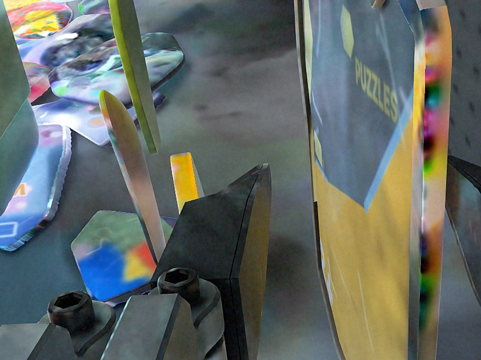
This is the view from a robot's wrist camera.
Q1. From the fingertips, how far forward (along the gripper axis) is the thin brownish package at pixel (x=146, y=214)? Don't use digits.
A1. sixteen centimetres

Q2. Question for the scene: gripper goes 51 centimetres ahead in its facing direction — is the point at (x=19, y=128) still beyond it? True or false?
A2. false

Q3. Which one's closer to the fingers, the point at (x=298, y=275) or the point at (x=45, y=258)?
A3. the point at (x=298, y=275)

Q4. How far to the left or right of where the gripper is pointing is the thin brownish package at pixel (x=146, y=214)? Don't use digits.
A4. ten centimetres to the left

Q5. In the wrist image, what vertical offset does the thin brownish package at pixel (x=146, y=214) have from the end effector's pointing axis? Don't use digits.
A5. nine centimetres down

